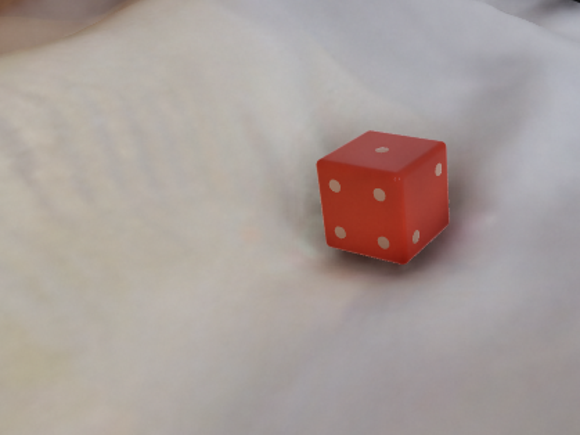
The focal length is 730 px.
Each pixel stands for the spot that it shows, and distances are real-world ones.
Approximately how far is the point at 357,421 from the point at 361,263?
0.142ft

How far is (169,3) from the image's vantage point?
0.15 m

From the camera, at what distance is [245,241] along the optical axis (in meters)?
0.12

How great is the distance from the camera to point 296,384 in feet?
0.31

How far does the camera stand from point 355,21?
0.531 feet

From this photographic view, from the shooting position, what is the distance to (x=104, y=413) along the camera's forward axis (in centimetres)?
9.4

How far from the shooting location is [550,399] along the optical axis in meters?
0.08

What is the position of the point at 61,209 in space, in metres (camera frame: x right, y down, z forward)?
(-0.031, -0.001, 0.113)

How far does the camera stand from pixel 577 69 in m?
0.15

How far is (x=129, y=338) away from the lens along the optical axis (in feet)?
0.34

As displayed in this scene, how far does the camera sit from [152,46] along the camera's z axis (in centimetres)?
13.5

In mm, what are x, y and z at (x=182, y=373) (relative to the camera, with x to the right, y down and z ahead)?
(-13, 20, 99)

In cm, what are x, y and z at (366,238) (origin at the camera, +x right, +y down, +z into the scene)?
(1.3, 0.3, 11.8)
